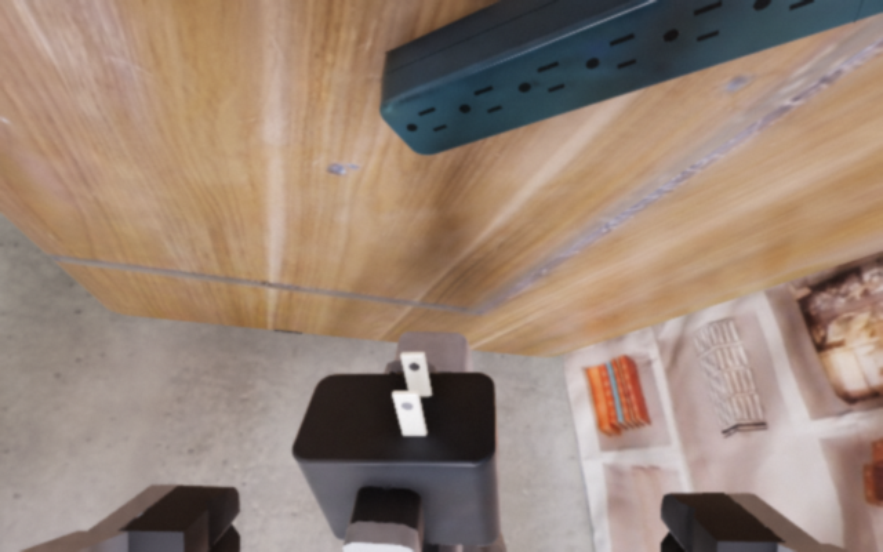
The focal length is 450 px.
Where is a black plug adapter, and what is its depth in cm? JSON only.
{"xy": [433, 414], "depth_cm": 12.1}
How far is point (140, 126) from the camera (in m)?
0.277
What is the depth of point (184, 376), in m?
0.672
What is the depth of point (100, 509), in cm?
59.1
